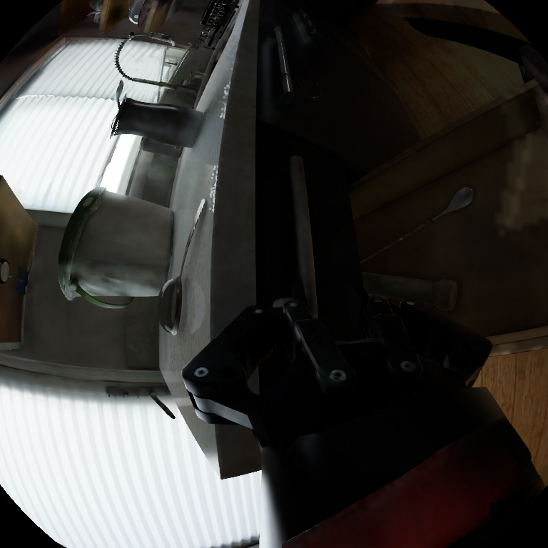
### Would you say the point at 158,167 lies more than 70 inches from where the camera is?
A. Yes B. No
B. No

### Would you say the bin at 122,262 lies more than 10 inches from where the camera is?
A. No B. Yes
B. Yes

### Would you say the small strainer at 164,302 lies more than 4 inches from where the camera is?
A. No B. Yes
B. Yes

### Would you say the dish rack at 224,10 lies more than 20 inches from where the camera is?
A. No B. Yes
B. Yes

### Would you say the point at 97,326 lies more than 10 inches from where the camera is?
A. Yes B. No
A. Yes

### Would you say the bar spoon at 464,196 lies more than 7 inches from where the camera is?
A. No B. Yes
B. Yes

